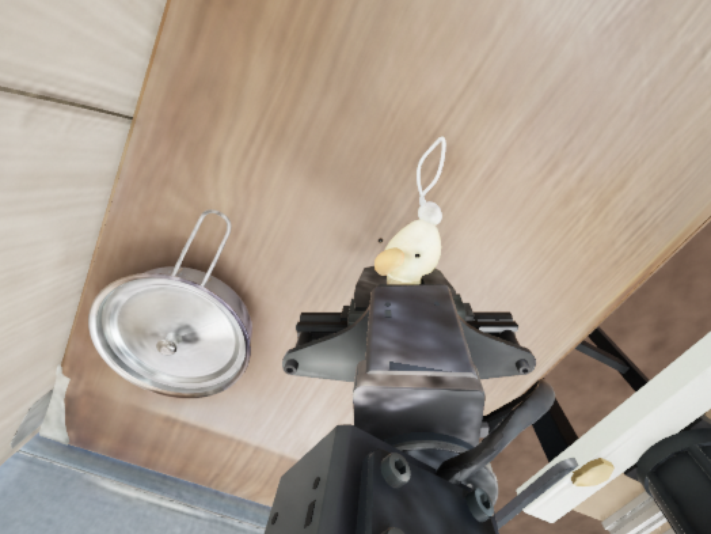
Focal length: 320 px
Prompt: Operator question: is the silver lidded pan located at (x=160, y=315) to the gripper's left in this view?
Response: yes

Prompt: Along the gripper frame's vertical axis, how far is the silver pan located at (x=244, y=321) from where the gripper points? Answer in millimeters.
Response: down: 46 millimeters

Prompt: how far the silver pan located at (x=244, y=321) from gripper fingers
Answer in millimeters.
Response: 121 millimeters

